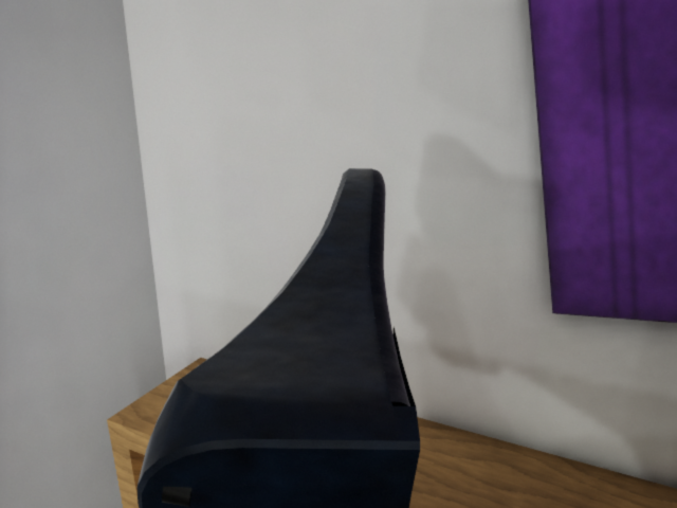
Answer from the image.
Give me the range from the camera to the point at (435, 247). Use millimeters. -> 176 mm.
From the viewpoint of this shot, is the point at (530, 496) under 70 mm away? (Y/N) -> N.
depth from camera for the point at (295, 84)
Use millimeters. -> 182 mm.
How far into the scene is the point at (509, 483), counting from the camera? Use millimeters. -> 167 mm.
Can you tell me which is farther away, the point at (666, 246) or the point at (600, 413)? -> The point at (600, 413).
